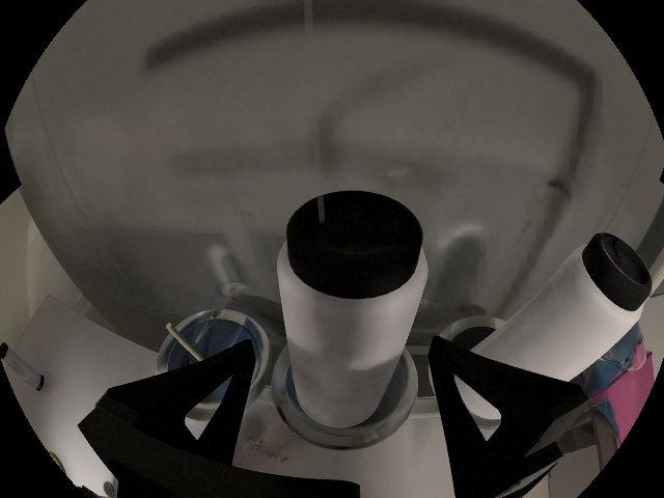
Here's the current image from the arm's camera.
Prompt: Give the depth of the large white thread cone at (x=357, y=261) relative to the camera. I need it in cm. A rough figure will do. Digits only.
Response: 6

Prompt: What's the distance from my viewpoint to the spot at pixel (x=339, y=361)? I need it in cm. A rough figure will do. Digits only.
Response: 8

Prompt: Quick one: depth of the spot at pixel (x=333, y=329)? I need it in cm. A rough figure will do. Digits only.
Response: 7

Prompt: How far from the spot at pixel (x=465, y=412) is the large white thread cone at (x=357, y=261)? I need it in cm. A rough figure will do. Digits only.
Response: 8

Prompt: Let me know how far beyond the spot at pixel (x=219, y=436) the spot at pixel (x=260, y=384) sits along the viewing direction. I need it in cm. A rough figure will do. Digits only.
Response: 12

